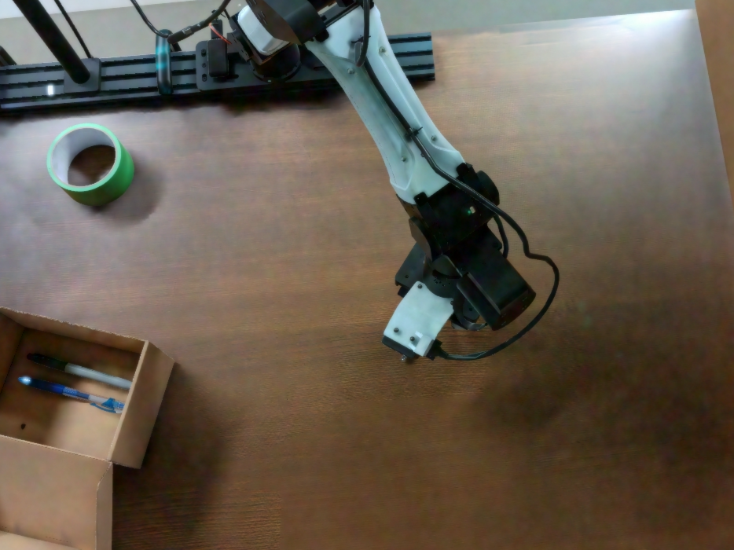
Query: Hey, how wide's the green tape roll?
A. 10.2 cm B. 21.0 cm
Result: A. 10.2 cm
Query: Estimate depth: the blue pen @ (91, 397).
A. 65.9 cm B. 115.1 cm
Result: B. 115.1 cm
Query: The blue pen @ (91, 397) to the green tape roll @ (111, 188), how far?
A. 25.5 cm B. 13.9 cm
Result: A. 25.5 cm
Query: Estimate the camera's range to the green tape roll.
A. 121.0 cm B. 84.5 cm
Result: A. 121.0 cm
